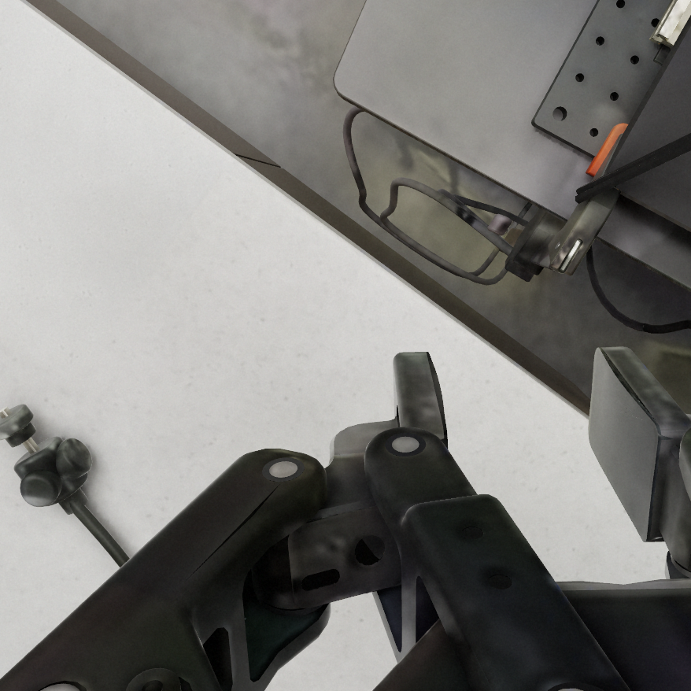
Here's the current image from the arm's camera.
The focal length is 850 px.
**Question:** Give me the depth of the black gooseneck clamp @ column 66, row 472.
A. 20.3 inches B. 40.7 inches C. 163.7 inches D. 81.6 inches
**Answer:** A. 20.3 inches

**Question:** How far does point column 525, row 312 lie from the point of view of this shot?
A. 25.4 inches B. 11.9 inches C. 54.2 inches
**Answer:** C. 54.2 inches

**Question:** What's the straight distance from the black gooseneck clamp @ column 66, row 472 over to point column 135, row 685?
A. 44.9 inches B. 70.4 inches C. 18.2 inches D. 28.6 inches
**Answer:** C. 18.2 inches

**Question:** How far is point column 135, row 685 from where the picture was taken?
A. 1.9 inches B. 3.1 inches
**Answer:** B. 3.1 inches

**Question:** Which sits in front relative to the camera, point column 182, row 505 or point column 134, row 4?
A. point column 134, row 4 B. point column 182, row 505
**Answer:** B. point column 182, row 505

**Question:** How far does point column 436, row 310 lie from the point of view of this shot?
A. 14.3 inches B. 20.3 inches
**Answer:** B. 20.3 inches

